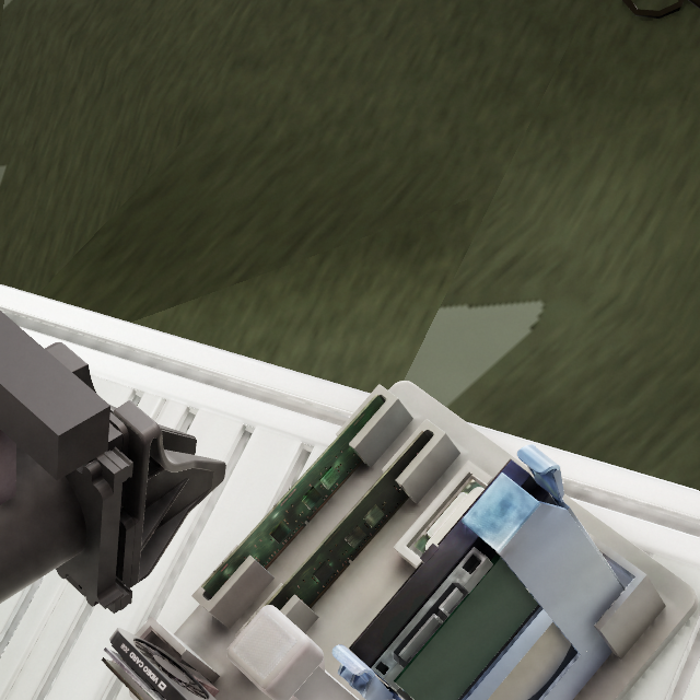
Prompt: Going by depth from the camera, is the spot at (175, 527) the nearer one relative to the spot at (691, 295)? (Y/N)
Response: Y

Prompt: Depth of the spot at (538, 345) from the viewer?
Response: approx. 191 cm

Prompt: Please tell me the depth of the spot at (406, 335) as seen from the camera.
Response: approx. 198 cm

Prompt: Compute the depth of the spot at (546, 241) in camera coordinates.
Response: approx. 197 cm

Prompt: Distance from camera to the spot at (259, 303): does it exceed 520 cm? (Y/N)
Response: N

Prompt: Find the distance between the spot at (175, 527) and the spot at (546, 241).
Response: approx. 122 cm

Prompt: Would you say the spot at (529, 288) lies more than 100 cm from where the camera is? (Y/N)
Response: Y

